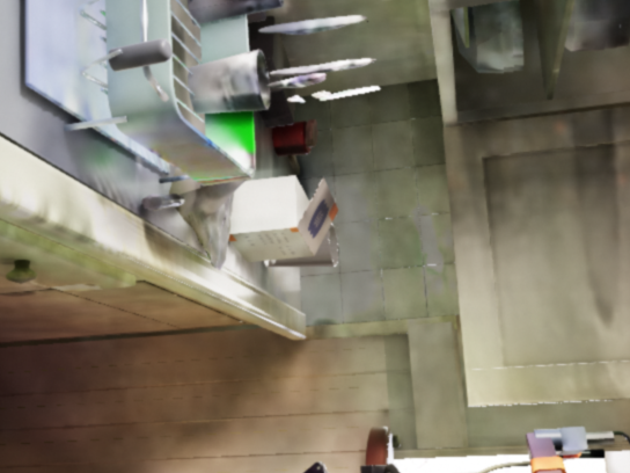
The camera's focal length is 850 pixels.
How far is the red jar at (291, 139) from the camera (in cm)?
166.2
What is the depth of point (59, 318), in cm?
159.5
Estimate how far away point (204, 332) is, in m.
1.863
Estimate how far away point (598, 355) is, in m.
1.175
